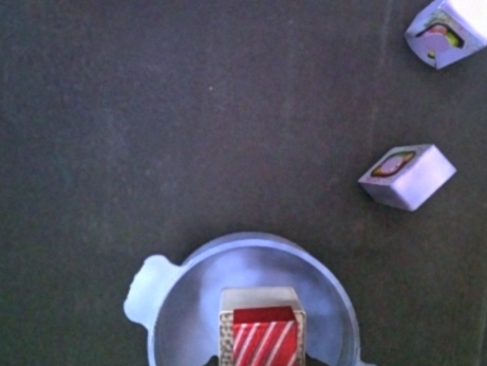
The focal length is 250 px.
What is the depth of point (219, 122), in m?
0.186
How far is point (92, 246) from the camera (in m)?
0.189
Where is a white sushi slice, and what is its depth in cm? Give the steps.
Location: (432, 41)
Endpoints: (431, 3), (478, 50)
Span in the image = √((478 - 431)² + (50 - 3)²) = 66 px
Actual span ≈ 4.3 cm
Distance = focal length × actual span / span in the image = 250 × 4.3 / 66 = 16.3 cm
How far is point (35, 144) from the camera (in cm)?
18.5
